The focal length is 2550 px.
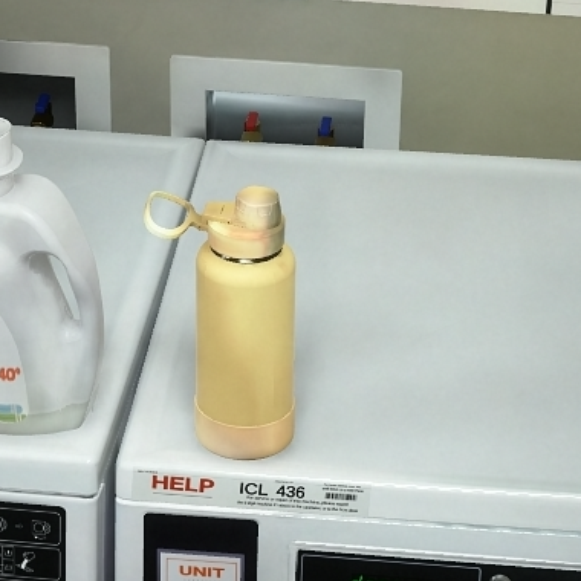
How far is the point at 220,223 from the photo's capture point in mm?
2278

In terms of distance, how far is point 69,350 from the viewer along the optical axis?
237.9 cm

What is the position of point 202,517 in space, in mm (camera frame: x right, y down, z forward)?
(-82, 211, 2372)

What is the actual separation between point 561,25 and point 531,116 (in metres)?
0.12

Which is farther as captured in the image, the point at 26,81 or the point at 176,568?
the point at 26,81

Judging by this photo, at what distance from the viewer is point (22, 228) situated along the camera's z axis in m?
2.30

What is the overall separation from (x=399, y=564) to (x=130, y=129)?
0.89 meters

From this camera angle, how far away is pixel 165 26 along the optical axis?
299.7cm

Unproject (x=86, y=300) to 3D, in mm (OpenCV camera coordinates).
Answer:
(-188, 9, 2346)

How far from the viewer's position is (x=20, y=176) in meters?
2.34

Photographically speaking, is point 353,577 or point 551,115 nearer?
point 353,577

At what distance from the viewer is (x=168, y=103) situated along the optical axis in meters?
3.05

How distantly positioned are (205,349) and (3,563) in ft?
0.96

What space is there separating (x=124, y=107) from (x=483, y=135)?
43.2 cm

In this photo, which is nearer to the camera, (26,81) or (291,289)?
(291,289)

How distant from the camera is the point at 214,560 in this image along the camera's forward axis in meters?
2.39

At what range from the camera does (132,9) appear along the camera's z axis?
2.99 metres
